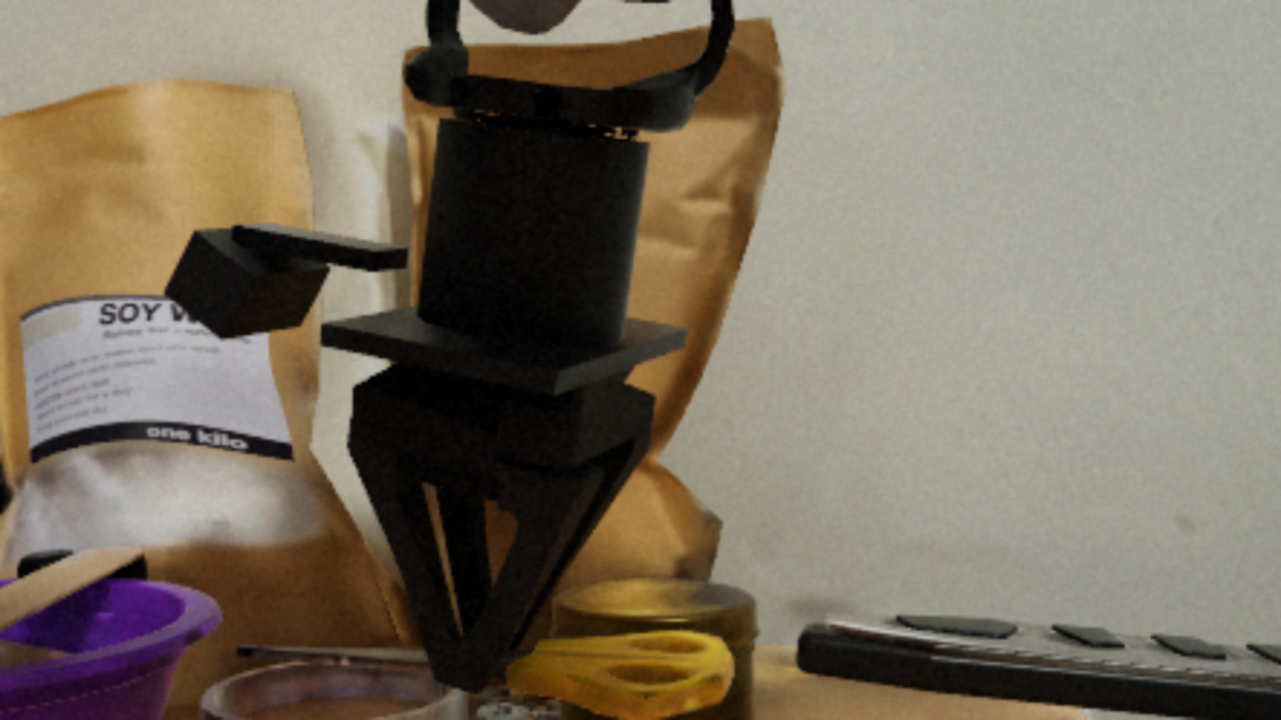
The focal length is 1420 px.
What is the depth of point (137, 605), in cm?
48.6
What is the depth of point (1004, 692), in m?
0.349
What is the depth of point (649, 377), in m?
0.514
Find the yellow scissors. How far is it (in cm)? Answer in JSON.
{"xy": [672, 669], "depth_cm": 38.3}
